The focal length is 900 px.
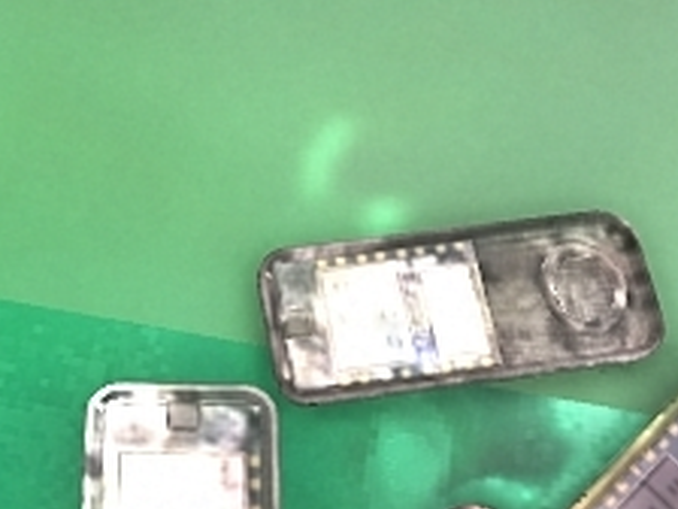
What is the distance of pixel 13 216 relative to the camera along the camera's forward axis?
26.5cm

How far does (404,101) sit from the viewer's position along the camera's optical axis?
1.002 ft

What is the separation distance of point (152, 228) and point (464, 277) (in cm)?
9.3

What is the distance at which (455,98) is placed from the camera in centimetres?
30.9

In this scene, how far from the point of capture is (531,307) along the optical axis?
278 mm

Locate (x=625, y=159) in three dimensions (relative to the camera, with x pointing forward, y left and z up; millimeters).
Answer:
(312, -85, 28)

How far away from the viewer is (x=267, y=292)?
0.859ft

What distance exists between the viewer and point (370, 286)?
0.269 m

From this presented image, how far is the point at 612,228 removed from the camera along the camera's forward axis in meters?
0.293

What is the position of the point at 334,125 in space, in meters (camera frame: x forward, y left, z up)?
(0.298, 0.004, 0.040)

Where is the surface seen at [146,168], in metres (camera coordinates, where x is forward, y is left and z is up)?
(0.280, 0.061, 0.027)

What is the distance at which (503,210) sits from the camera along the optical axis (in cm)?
29.7

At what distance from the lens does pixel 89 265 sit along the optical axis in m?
0.264
